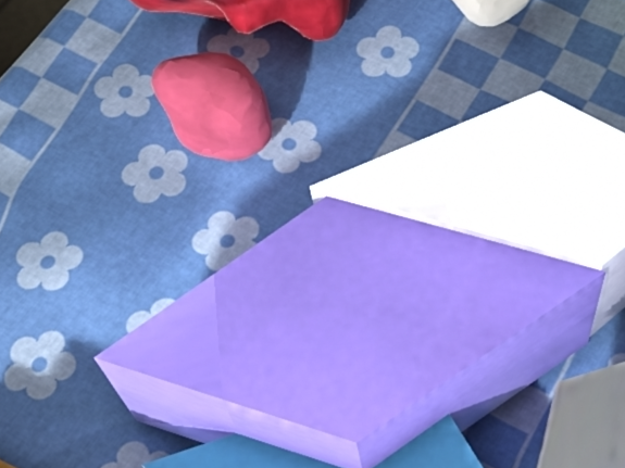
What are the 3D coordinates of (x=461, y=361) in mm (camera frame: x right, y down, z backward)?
(54, 46, -444)

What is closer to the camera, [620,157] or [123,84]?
[620,157]

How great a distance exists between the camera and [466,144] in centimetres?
48.1

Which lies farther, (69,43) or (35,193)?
(69,43)

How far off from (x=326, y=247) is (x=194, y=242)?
10.6 centimetres

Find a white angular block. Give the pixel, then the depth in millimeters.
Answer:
(477, 171), 475 millimeters

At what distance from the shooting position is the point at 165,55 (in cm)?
60.9

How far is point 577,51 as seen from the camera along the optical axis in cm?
58.8

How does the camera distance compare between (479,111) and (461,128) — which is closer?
(461,128)

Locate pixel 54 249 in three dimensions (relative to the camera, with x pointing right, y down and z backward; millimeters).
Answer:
(-116, 7, -565)

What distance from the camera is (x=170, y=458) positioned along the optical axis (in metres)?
0.479

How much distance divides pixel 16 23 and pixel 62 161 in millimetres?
1007

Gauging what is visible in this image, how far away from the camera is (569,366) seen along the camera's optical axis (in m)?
0.514

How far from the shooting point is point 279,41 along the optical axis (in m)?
0.607

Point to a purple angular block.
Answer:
(317,328)

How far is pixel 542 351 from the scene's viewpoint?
0.485 meters

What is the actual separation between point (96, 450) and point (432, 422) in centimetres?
14.4

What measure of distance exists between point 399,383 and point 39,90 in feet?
0.864

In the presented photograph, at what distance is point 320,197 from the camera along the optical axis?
48.4 cm
